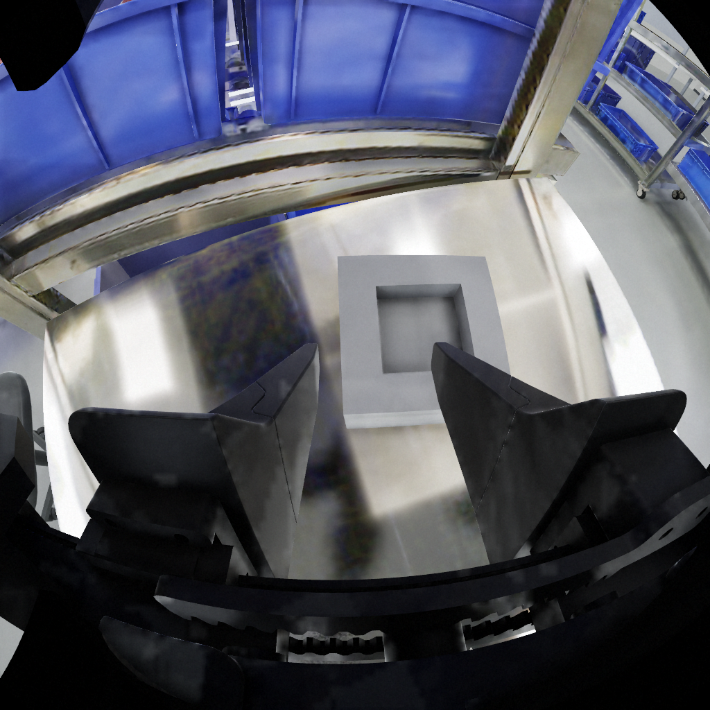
How far left/right, up/down and in/out from the fingertips is the surface at (520, 48)? In inches, please. Digits only. Use signs: + is right and up and forward.
Answer: [+7.9, +10.2, +11.1]
Is the surface at (125, 100) to your left, gripper-wise?
Answer: Yes
Tool tip moves 10 in along its heading. Still short of the surface at (185, 70) afterwards?
Answer: No
Operator check: the surface at (185, 70) left or right of TCP?
Answer: left
How far is the surface at (125, 100) beyond where the jaws currently end, along the gripper axis? In inches, please. Digits only.
Answer: 7.0
